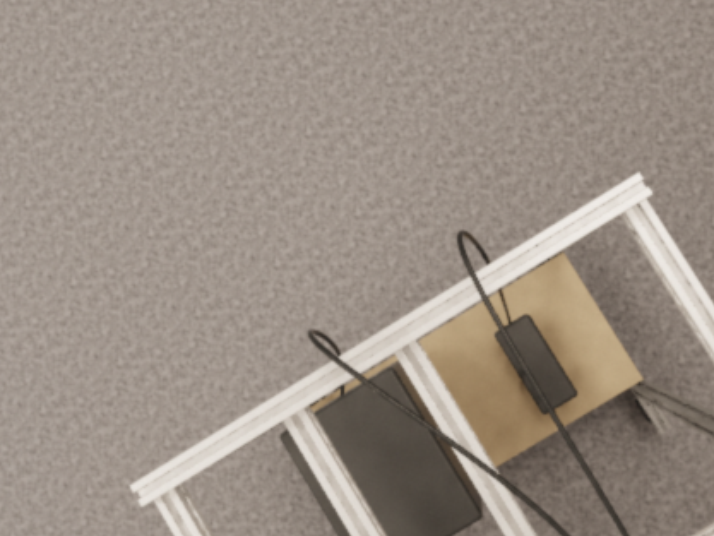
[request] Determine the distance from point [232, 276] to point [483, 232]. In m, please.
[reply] Approx. 0.43 m
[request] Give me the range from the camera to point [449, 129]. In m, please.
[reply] Approx. 1.20 m
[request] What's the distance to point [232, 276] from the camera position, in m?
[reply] Approx. 1.25 m
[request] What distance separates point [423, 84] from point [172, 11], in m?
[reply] Approx. 0.45 m
